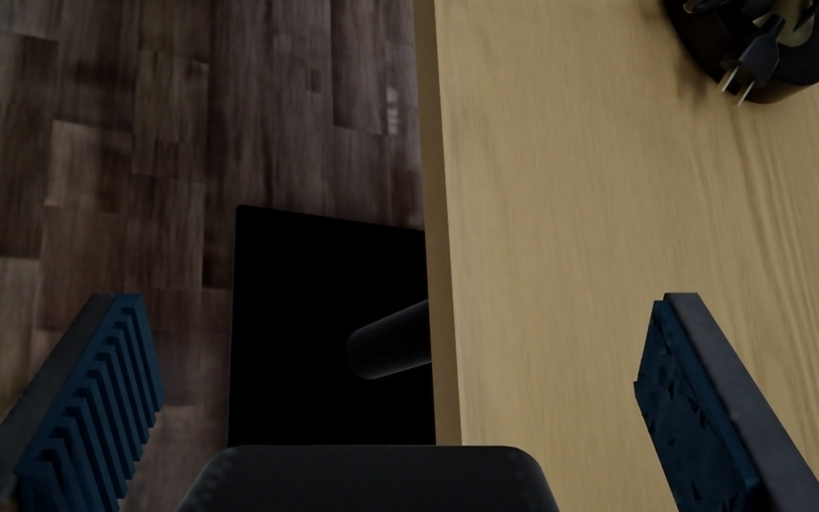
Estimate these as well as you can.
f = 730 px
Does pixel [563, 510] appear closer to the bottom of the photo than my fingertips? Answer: Yes.
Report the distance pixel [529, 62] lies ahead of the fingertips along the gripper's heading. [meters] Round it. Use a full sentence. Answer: Projected onto the approach axis, the distance from the fingertips to pixel [529, 62] comes to 0.25 meters.
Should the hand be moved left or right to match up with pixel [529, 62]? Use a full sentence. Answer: To bring the tool in line with pixel [529, 62], nudge it right.
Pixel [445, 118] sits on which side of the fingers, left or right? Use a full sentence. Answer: Relative to the gripper, pixel [445, 118] is on the right.
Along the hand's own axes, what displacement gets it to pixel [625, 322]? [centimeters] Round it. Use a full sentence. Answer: The TCP reaches pixel [625, 322] after a tool-frame translation of 10 centimeters to the right, 12 centimeters down and 17 centimeters forward.
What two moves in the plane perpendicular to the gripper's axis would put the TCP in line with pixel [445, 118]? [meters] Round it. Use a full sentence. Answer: The in-plane displacement from the gripper axis to pixel [445, 118] amounts to 0.02 meters to the right and 0.03 meters down.
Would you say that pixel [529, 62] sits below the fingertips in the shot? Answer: No.
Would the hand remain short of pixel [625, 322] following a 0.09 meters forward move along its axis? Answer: yes
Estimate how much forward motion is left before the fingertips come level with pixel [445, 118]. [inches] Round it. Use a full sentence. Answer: The remaining forward travel before the fingers are even with pixel [445, 118] is 8 inches.
